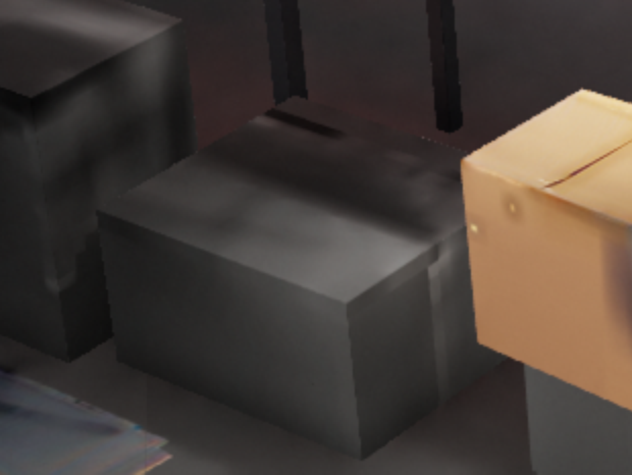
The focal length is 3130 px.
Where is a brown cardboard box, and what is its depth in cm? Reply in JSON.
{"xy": [598, 229], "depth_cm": 356.9}
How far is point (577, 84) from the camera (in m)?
4.92
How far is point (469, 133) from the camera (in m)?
4.78
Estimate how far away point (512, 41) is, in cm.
505.8
